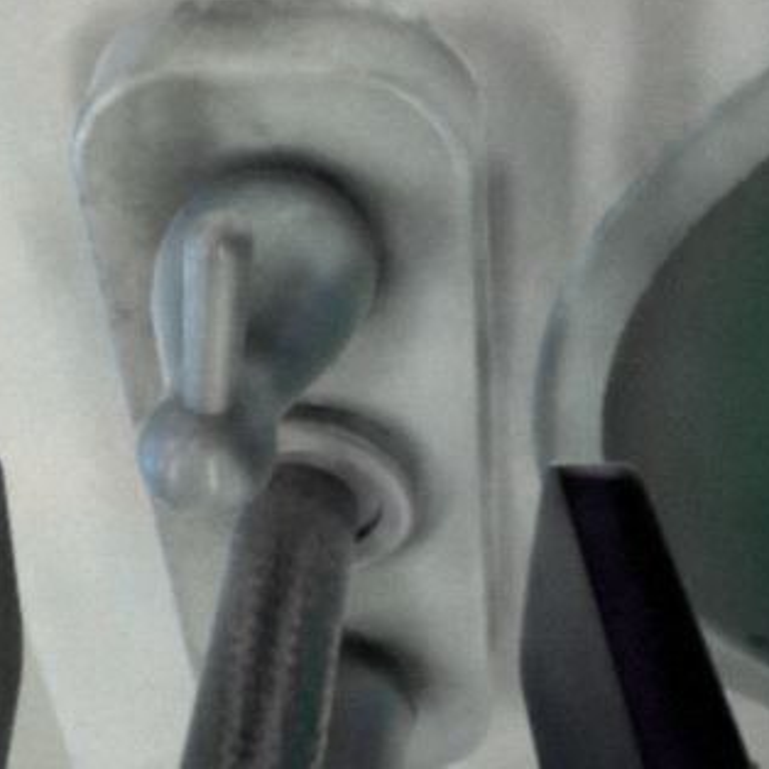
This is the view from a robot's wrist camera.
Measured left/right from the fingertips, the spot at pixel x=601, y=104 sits 47 mm right.
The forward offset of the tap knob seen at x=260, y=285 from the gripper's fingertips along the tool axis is 65 mm.
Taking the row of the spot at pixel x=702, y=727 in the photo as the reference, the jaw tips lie above it.
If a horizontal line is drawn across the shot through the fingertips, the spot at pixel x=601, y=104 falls above it.
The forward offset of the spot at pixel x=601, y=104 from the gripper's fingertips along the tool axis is 97 mm.
